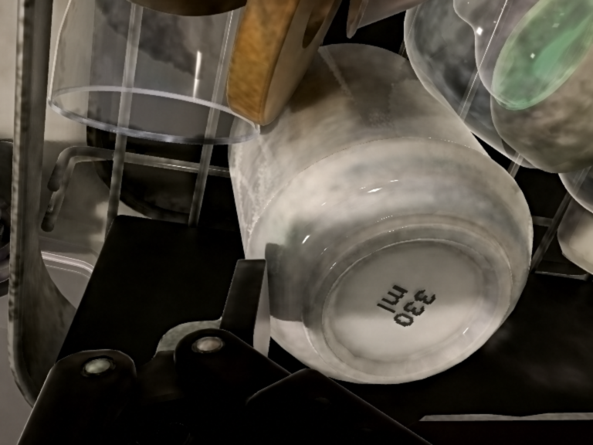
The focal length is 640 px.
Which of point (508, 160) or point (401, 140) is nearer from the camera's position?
point (401, 140)

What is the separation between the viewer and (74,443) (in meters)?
0.090

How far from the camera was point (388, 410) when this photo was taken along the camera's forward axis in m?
0.187

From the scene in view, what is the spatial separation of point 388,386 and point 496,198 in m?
0.072

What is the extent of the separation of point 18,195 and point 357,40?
0.167 m

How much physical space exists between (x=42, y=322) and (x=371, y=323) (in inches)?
4.78

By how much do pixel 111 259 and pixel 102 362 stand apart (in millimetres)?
113

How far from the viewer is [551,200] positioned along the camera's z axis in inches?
13.12

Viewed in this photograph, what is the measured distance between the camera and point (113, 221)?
0.238 meters

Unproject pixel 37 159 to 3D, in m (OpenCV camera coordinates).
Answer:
(-0.081, -0.020, 0.199)

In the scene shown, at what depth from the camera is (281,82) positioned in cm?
15.7

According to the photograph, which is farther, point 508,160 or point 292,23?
point 508,160

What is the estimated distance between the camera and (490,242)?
6.05 inches

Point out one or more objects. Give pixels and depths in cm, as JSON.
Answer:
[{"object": "metal dish rack", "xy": [118, 299], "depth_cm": 19.9}]

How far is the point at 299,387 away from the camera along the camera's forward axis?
0.093 m

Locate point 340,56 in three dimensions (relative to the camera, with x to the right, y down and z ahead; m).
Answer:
(0.014, -0.054, 0.205)

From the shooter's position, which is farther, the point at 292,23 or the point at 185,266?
the point at 185,266

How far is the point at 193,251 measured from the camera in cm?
23.3
